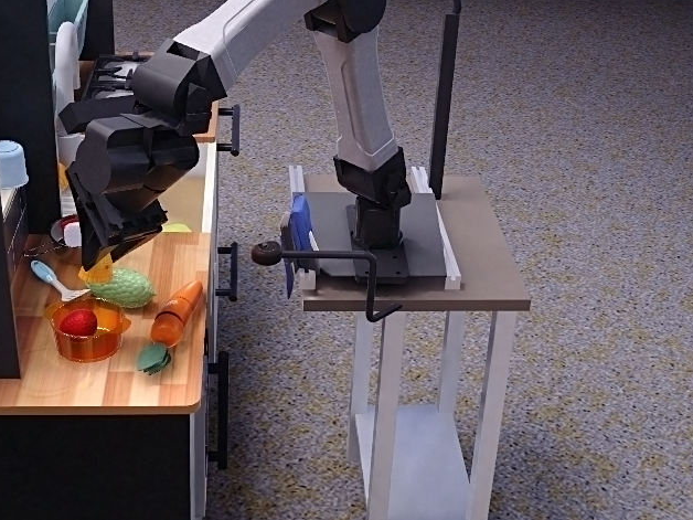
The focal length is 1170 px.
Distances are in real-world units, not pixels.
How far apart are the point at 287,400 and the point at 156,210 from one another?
0.937m

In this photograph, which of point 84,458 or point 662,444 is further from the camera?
point 662,444

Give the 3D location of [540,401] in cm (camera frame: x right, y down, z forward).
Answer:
(36.5, 26.5, 221.0)

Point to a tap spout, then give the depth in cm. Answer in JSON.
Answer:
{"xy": [64, 54], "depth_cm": 163.2}

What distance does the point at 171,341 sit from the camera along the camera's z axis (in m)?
1.345

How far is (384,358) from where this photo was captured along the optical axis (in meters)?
1.584

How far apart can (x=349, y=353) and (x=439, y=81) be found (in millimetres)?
799

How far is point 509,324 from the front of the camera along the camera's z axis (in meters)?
1.574

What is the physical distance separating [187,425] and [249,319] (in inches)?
41.42

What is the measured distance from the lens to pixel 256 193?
289.2cm

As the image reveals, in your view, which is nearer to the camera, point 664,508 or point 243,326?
point 664,508

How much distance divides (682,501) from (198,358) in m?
1.015

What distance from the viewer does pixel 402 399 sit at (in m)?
2.194

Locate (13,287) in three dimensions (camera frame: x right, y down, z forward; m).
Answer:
(-0.414, 0.034, 1.465)

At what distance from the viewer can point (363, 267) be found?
4.955 feet

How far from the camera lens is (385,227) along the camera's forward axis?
1538 mm

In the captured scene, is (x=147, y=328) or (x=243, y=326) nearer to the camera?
(x=147, y=328)

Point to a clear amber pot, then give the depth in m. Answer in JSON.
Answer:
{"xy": [110, 316], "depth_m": 1.382}

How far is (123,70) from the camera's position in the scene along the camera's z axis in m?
2.075
